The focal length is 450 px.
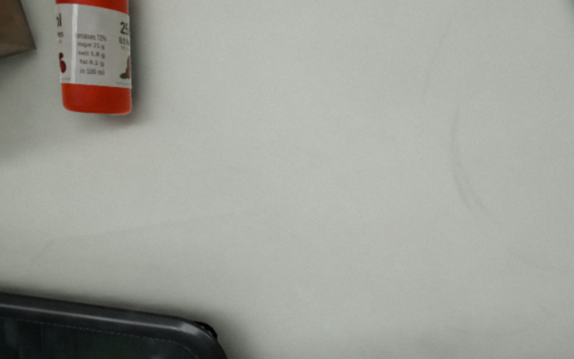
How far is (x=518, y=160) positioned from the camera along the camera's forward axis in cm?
23.0

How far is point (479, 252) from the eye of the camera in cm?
24.2

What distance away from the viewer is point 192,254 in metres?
0.29

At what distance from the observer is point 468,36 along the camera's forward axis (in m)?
0.23

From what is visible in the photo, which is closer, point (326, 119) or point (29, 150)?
point (326, 119)

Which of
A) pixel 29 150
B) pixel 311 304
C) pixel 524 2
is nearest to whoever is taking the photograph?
pixel 524 2

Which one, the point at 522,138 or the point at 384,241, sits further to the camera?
the point at 384,241

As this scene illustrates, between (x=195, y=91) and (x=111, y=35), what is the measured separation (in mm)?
48

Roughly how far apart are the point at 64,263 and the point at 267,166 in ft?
0.50

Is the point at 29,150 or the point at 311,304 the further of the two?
the point at 29,150

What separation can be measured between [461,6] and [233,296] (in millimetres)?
212

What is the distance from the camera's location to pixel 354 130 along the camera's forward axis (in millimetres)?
252

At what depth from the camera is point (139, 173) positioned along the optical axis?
0.954 feet

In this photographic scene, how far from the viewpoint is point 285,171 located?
266 millimetres

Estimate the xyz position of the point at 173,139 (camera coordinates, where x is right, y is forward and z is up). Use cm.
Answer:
(-6.5, 28.2, 2.3)

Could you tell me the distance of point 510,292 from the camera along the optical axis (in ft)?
0.79

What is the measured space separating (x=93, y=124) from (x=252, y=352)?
169mm

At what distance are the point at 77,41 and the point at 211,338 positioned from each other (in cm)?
17.0

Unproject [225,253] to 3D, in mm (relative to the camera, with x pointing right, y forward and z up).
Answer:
(-36, 284, -46)

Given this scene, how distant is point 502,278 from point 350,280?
0.09 metres

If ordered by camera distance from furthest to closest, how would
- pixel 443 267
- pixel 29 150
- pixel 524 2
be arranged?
pixel 29 150 > pixel 443 267 > pixel 524 2

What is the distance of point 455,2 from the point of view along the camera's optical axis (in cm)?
22.9

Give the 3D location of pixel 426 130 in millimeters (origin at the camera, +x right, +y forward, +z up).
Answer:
(77, 241, 27)
